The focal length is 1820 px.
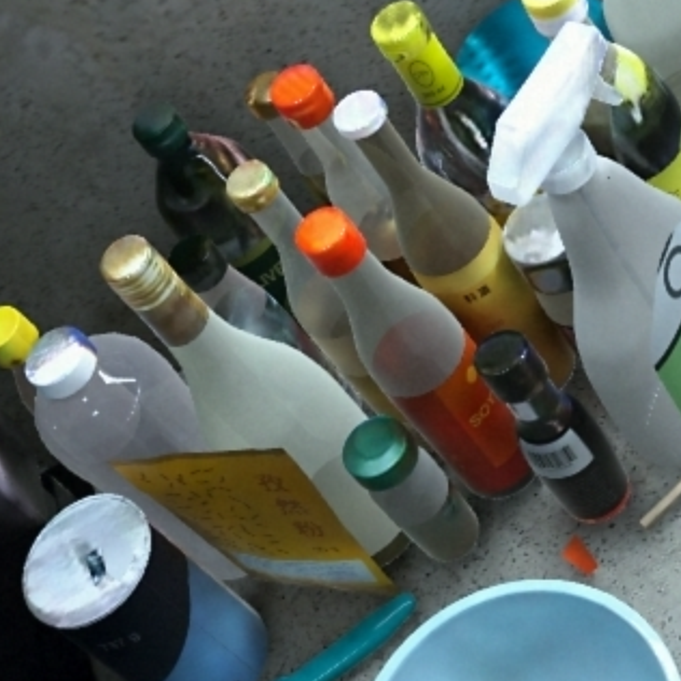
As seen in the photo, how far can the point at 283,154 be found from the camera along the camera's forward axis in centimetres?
117.5

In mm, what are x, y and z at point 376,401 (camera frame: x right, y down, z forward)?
(22, 37, 1106)

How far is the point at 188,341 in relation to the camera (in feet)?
3.190

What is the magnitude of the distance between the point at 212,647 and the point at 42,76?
1.153 ft

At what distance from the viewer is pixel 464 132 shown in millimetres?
1019

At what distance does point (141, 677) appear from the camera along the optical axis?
42.16 inches

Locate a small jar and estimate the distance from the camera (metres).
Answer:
(451, 529), 1.067 metres

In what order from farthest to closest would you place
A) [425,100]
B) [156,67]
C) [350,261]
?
[156,67] > [425,100] > [350,261]

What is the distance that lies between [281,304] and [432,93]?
21.5cm

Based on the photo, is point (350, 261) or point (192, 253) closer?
point (350, 261)

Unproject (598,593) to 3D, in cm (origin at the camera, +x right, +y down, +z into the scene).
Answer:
(13.4, 13.2, 94.2)

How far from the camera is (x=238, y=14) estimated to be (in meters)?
1.089

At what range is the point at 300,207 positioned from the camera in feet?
3.974

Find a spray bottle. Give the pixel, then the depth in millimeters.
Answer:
(630, 289), 957 millimeters

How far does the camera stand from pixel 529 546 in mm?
1078

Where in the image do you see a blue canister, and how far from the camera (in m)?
(216,660), 1.083 m

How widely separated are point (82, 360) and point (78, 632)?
152 millimetres

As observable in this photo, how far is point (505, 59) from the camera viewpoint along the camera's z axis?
1.102 meters

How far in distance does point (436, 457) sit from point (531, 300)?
13.5cm

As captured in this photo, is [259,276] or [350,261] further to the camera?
[259,276]
